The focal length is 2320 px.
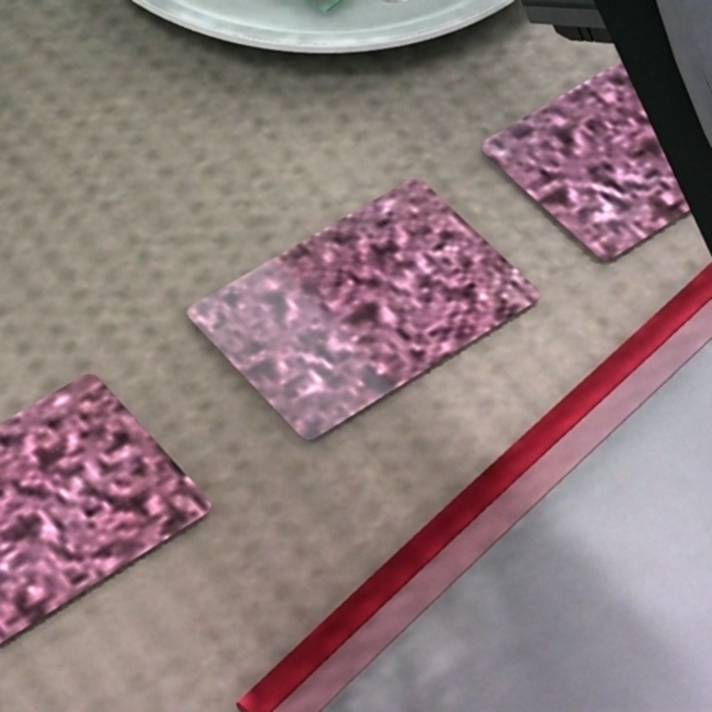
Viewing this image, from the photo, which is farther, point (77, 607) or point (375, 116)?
point (375, 116)

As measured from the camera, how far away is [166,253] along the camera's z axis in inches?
26.78

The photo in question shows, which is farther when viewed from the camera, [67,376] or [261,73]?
[261,73]

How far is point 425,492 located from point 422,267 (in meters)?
0.078

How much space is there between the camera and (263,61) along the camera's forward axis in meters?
0.729

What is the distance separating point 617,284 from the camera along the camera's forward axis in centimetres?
67.8

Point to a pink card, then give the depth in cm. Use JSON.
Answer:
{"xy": [293, 321], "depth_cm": 66.3}

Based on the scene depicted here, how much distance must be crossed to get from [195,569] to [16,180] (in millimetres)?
149

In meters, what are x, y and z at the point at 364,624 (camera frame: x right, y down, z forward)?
(0.002, 0.069, 0.601)

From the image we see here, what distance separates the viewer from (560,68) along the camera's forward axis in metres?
0.731

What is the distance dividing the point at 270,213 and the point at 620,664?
180mm

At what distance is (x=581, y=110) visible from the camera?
716 millimetres

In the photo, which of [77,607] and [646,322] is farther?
[646,322]

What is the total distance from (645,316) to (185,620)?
0.540ft

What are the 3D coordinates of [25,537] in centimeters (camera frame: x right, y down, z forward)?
(-8.8, 4.8, 61.6)

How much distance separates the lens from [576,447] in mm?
637

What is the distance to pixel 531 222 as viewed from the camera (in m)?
0.691

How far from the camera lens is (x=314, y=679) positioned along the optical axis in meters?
0.591
